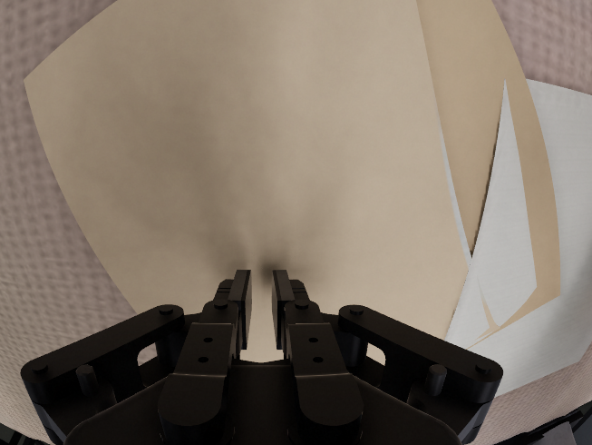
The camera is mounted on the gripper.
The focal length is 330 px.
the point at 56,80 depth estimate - 113 mm
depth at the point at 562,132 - 141 mm
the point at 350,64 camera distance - 124 mm
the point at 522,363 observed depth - 236 mm
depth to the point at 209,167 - 140 mm
